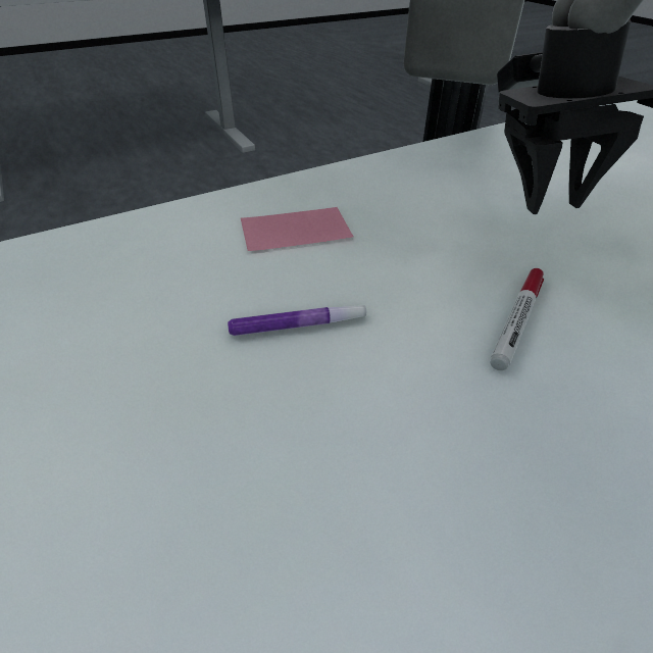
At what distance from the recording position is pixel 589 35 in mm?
334

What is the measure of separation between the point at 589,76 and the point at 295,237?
1.034ft

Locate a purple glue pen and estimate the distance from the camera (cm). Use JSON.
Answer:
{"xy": [246, 322], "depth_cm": 42.0}

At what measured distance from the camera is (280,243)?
1.765ft

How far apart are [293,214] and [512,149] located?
26.5cm

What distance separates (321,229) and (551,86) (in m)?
0.275

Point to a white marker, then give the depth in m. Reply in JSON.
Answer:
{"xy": [516, 320], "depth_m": 0.421}

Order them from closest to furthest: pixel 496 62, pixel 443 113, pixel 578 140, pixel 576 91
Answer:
pixel 576 91, pixel 578 140, pixel 496 62, pixel 443 113

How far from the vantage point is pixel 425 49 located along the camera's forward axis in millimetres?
763

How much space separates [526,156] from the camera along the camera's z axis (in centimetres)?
42.3

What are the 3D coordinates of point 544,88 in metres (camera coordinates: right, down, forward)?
(0.172, -0.189, 0.373)

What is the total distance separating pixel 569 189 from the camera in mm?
441

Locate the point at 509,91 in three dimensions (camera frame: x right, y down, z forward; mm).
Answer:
(155, -199, 400)

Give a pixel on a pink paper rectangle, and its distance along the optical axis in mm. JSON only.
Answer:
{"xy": [310, 230], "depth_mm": 560}

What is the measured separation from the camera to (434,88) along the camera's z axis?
901 mm

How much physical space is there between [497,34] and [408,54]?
139mm

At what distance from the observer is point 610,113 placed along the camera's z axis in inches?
14.35

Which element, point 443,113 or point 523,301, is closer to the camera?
point 523,301

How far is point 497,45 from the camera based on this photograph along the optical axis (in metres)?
0.725

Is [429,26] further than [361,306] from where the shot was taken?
Yes
